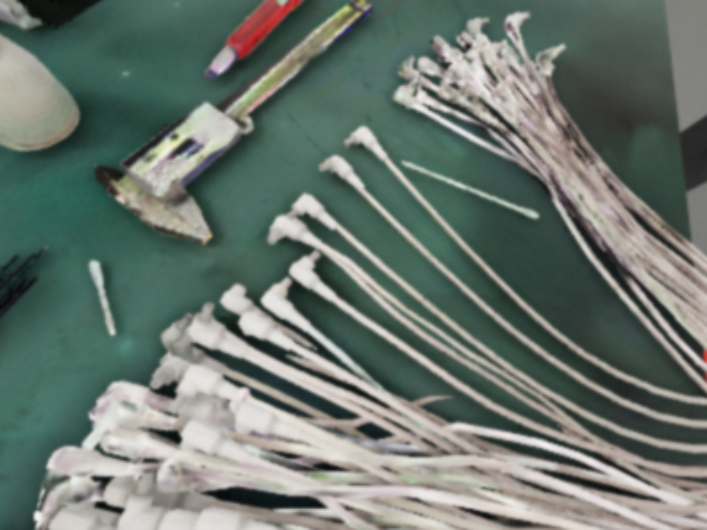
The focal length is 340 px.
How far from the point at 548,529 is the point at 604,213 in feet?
0.56

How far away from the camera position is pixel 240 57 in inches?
8.81

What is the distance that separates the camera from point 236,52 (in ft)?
0.72

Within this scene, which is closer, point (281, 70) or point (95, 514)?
point (95, 514)

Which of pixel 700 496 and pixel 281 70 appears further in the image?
pixel 281 70

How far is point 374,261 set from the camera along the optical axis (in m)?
0.19

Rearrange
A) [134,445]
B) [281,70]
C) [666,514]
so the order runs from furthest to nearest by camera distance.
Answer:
[281,70] > [666,514] > [134,445]

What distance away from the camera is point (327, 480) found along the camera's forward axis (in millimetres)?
151

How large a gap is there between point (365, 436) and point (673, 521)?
146mm

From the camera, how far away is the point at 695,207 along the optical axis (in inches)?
45.57

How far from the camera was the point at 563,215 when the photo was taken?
215 mm

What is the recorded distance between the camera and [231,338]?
169 millimetres

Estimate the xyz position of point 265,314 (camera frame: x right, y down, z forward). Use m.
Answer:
(-0.044, 0.022, 0.181)

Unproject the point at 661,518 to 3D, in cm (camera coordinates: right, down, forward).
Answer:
(14.2, 11.2, 16.4)

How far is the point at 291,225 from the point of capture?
0.603 feet

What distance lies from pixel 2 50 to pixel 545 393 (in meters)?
0.31

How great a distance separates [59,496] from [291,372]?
0.09 meters

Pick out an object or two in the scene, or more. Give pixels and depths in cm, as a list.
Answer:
- small white bottle (45, 115): 18.0 cm
